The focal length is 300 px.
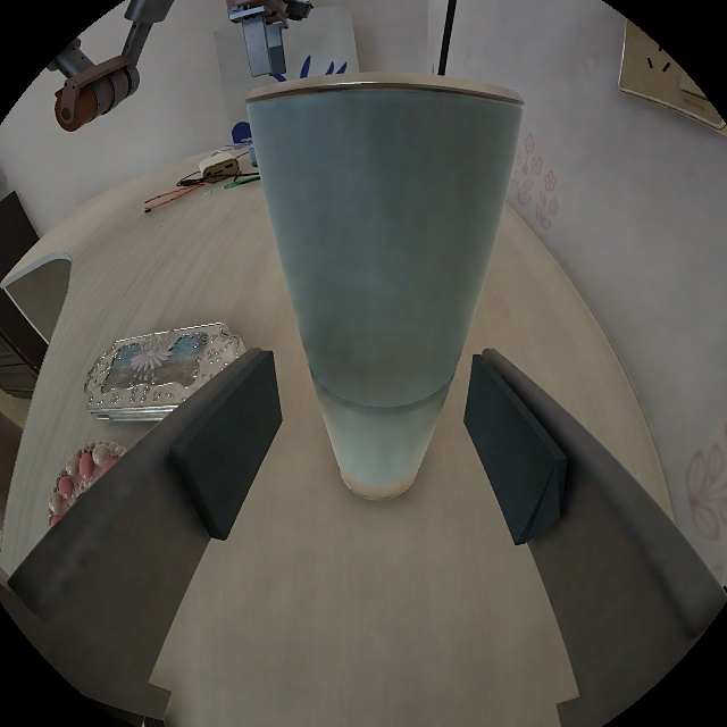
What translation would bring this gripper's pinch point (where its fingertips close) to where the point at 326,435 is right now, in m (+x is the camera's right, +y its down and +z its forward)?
(-0.019, 0.027, 0.058)

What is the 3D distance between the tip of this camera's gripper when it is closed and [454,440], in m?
0.073

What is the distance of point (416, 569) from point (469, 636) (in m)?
0.039

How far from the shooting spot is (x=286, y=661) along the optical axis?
0.241ft

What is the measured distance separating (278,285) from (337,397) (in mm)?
170

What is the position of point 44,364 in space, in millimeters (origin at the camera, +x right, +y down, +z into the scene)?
(-310, 1, 172)

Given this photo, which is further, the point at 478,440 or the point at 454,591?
the point at 454,591

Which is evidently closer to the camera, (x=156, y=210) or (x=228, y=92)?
(x=156, y=210)

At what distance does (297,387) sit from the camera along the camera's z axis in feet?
0.498

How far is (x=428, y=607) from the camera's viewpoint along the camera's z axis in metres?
0.088

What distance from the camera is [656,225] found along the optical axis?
10.2 cm

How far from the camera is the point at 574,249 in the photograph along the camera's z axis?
0.193 m

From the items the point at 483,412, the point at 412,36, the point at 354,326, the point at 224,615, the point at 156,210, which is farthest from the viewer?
the point at 412,36

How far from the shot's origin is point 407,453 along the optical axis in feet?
0.244

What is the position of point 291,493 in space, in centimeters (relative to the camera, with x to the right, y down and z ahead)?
(-3.1, 5.6, 11.9)

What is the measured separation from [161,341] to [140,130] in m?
0.965

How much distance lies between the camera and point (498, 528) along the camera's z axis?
0.345ft

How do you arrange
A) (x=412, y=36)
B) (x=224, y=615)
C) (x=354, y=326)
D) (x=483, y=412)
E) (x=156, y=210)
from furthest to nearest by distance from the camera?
(x=412, y=36), (x=156, y=210), (x=224, y=615), (x=483, y=412), (x=354, y=326)

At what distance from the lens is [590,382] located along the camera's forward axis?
14.6 cm

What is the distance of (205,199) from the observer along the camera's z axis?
34.6 centimetres

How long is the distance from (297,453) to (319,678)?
0.103 meters

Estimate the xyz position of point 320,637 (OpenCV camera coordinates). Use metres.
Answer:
(-0.017, 0.107, 0.081)

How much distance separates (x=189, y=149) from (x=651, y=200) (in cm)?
102.4

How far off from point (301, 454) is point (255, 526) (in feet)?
0.129

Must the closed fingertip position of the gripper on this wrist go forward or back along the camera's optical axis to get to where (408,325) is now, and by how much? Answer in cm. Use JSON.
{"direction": "back", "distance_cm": 4.2}

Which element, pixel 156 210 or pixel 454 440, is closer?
pixel 454 440

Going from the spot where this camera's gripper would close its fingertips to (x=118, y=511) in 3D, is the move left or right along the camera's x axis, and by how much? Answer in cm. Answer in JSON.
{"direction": "left", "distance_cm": 3.1}
